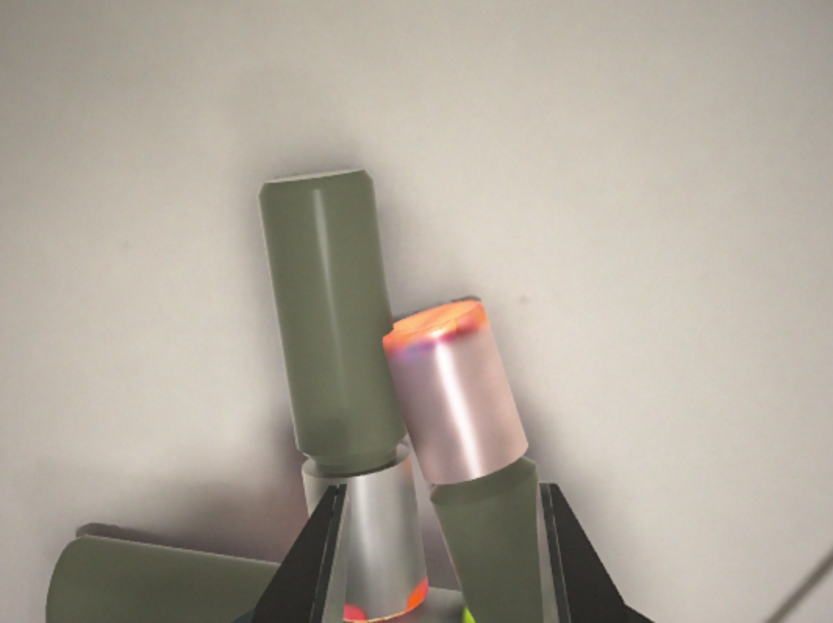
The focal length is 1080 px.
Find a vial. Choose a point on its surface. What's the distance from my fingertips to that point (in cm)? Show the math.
Where the fingertips would meet: at (443, 495), depth ≈ 14.9 cm
Vial: at (344, 253), depth ≈ 17.7 cm
Forward = object depth - fingertip depth = 17.7 - 14.9 = 2.8 cm
Right of the fingertips ≈ -1.7 cm
Down from the fingertips ≈ -3.5 cm
Straight-line distance = √(forward² + right² + down²) = √(2.8² + (-1.7)² + (-3.5)²) = 4.8 cm
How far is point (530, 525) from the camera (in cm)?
18.6
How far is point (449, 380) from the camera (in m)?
0.180
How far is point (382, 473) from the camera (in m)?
0.185
